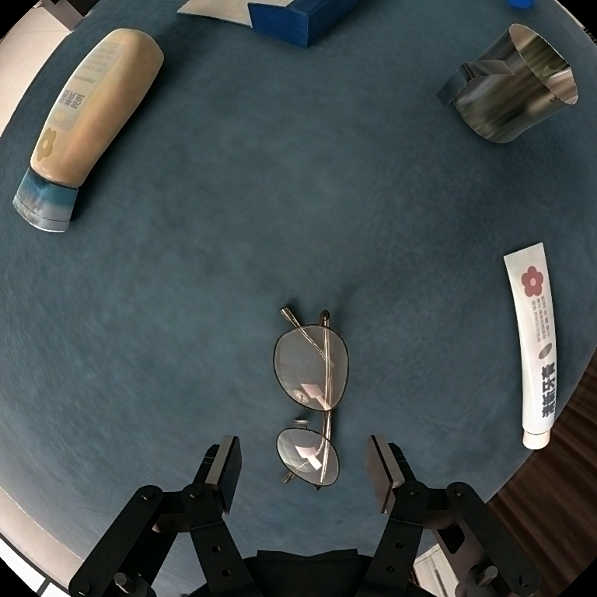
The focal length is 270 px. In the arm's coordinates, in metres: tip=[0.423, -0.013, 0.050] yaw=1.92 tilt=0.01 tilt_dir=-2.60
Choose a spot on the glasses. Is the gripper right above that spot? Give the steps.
Glasses: pixel (315, 366)
Where the gripper would land: (302, 403)
Offset right in the image ≈ 0.006 m
Offset up in the image ≈ 0.036 m
Image right, in the arm's axes = (cos(yaw), sin(yaw)) = (cos(1.92), sin(1.92)) = (-0.342, 0.940)
Image up, in the arm's axes = (-sin(yaw), cos(yaw)) = (-0.940, -0.342)
Move = offset right × image right + offset up × image up = 0.006 × (-0.342, 0.940) + 0.036 × (-0.940, -0.342) = (-0.036, -0.007) m
New position = tip + move = (0.423, -0.013) + (-0.036, -0.007) = (0.387, -0.020) m
Length of the move = √((-0.036)² + (-0.007)²) = 0.037 m
Lined up (within 0.02 m)? 0.037 ≥ 0.02, so no
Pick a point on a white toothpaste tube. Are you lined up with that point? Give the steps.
White toothpaste tube: pixel (538, 406)
Where the gripper would land: (302, 403)
Offset right in the image ≈ 0.199 m
Offset up in the image ≈ -0.017 m
Image right, in the arm's axes = (cos(yaw), sin(yaw)) = (cos(1.92), sin(1.92)) = (-0.342, 0.940)
Image up, in the arm's axes = (-sin(yaw), cos(yaw)) = (-0.940, -0.342)
Move = offset right × image right + offset up × image up = 0.199 × (-0.342, 0.940) + (-0.017) × (-0.940, -0.342) = (-0.052, 0.193) m
New position = tip + move = (0.423, -0.013) + (-0.052, 0.193) = (0.371, 0.180) m
Length of the move = √((-0.052)² + 0.193²) = 0.200 m
Lined up (within 0.02 m)? 0.200 ≥ 0.02, so no
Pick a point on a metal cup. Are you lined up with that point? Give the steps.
Metal cup: pixel (501, 106)
Where the gripper would land: (302, 403)
Offset right in the image ≈ 0.124 m
Offset up in the image ≈ 0.200 m
Image right, in the arm's axes = (cos(yaw), sin(yaw)) = (cos(1.92), sin(1.92)) = (-0.342, 0.940)
Image up, in the arm's axes = (-sin(yaw), cos(yaw)) = (-0.940, -0.342)
Move = offset right × image right + offset up × image up = 0.124 × (-0.342, 0.940) + 0.200 × (-0.940, -0.342) = (-0.230, 0.048) m
New position = tip + move = (0.423, -0.013) + (-0.230, 0.048) = (0.193, 0.035) m
Length of the move = √((-0.230)² + 0.048²) = 0.235 m
Lined up (within 0.02 m)? 0.235 ≥ 0.02, so no
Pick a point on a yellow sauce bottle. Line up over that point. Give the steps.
Yellow sauce bottle: pixel (64, 140)
Where the gripper would land: (302, 403)
Offset right in the image ≈ -0.154 m
Offset up in the image ≈ 0.179 m
Image right, in the arm's axes = (cos(yaw), sin(yaw)) = (cos(1.92), sin(1.92)) = (-0.342, 0.940)
Image up, in the arm's axes = (-sin(yaw), cos(yaw)) = (-0.940, -0.342)
Move = offset right × image right + offset up × image up = -0.154 × (-0.342, 0.940) + 0.179 × (-0.940, -0.342) = (-0.116, -0.206) m
New position = tip + move = (0.423, -0.013) + (-0.116, -0.206) = (0.307, -0.219) m
Length of the move = √((-0.116)² + (-0.206)²) = 0.236 m
Lined up before the move (within 0.02 m)? 0.236 ≥ 0.02, so no
